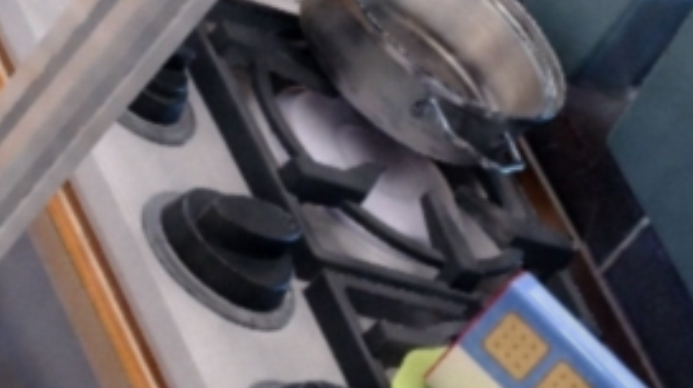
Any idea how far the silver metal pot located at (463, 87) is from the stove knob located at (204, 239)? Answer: 0.21 m
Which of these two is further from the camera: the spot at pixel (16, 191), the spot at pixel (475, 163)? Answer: the spot at pixel (475, 163)
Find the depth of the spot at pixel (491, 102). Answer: 2.05 m
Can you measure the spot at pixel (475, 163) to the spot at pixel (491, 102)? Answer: 0.05 m
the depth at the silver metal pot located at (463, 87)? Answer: 2.05 m
